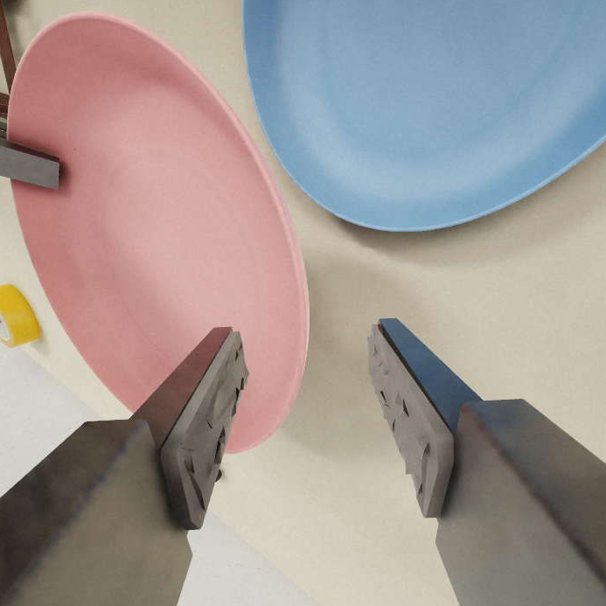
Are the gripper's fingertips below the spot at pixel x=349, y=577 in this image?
No.
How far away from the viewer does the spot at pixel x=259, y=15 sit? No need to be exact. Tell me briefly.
The spot at pixel x=259, y=15 sits 6 inches from the camera.
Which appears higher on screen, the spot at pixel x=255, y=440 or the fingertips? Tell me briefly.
The fingertips are higher in the image.
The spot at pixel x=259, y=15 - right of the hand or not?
no
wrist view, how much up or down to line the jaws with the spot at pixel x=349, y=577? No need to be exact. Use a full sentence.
To bring the jaws onto the spot at pixel x=349, y=577 vertically in the wrist view, the gripper should travel 15 inches down.
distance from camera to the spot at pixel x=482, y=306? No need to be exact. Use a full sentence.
From the viewpoint of this photo, the spot at pixel x=482, y=306 is 7 inches away.
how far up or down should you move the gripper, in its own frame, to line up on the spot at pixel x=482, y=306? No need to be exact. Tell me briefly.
Move 1 inch down.
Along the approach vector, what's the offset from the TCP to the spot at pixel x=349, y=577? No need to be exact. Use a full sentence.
The axial distance from the jaws to the spot at pixel x=349, y=577 is 6 inches.
